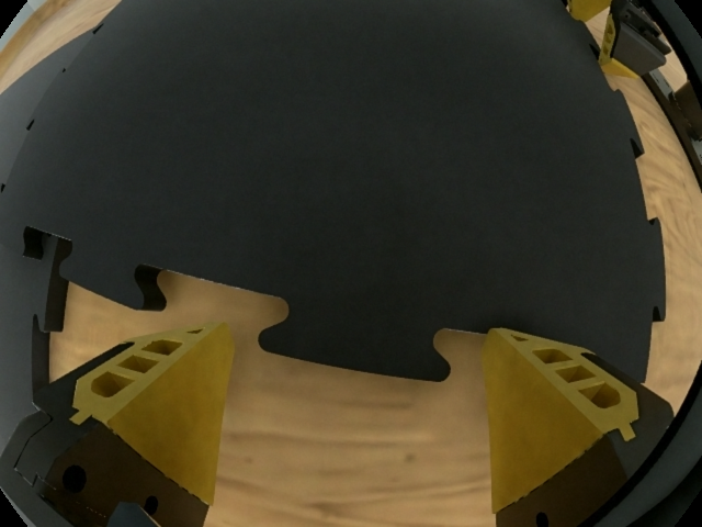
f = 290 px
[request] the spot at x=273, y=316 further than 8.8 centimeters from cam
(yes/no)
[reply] yes
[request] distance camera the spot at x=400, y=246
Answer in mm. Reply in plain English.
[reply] Looking through the camera, the spot at x=400, y=246 is about 100 millimeters away.
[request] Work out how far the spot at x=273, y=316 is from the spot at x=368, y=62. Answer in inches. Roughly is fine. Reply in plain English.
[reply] The straight-line distance between the spot at x=273, y=316 and the spot at x=368, y=62 is 5 inches.
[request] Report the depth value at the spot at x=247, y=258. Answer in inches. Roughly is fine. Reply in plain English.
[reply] From the viewpoint of this photo, the spot at x=247, y=258 is 4 inches away.
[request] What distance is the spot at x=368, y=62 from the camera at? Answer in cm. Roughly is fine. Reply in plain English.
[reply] From the viewpoint of this photo, the spot at x=368, y=62 is 12 centimeters away.
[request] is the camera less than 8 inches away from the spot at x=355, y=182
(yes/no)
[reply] yes
